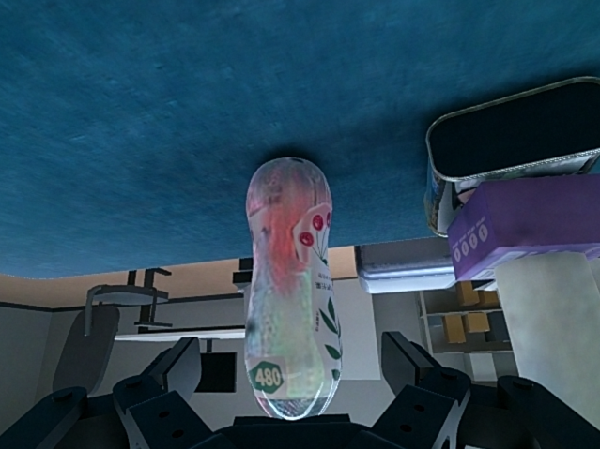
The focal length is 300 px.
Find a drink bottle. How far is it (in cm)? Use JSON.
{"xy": [306, 317], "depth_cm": 18.8}
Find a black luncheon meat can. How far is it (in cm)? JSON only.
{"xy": [488, 136], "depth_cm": 18.2}
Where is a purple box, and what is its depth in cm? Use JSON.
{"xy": [494, 214], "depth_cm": 17.4}
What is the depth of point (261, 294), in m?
0.20
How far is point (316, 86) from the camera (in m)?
0.17
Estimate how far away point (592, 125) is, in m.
0.16
